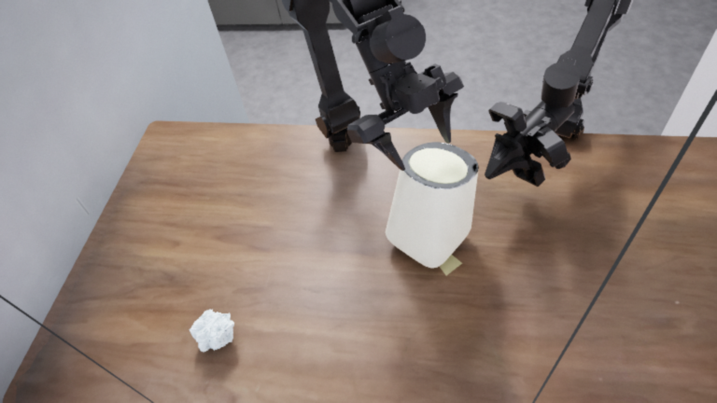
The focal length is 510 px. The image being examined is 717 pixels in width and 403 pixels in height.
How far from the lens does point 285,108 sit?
7.823 feet

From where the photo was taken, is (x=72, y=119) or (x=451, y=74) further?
(x=72, y=119)

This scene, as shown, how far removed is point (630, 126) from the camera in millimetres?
2111

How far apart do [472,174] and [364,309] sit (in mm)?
310

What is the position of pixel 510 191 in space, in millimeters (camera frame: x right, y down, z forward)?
(313, -20, 1059)

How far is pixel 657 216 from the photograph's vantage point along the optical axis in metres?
0.99

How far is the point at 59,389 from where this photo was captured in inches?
35.34

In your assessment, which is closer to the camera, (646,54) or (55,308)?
(55,308)

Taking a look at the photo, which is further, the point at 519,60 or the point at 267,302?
the point at 519,60

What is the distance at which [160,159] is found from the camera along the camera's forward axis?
3.993 feet

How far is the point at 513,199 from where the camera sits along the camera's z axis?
1047 mm

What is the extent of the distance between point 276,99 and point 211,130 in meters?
1.21

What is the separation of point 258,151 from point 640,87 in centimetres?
184.1

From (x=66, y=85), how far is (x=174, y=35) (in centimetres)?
45.3

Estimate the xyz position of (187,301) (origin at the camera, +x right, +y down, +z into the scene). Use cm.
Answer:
(-32.7, 19.1, 97.8)

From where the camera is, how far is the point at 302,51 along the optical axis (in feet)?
8.64

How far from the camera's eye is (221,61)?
1.71m
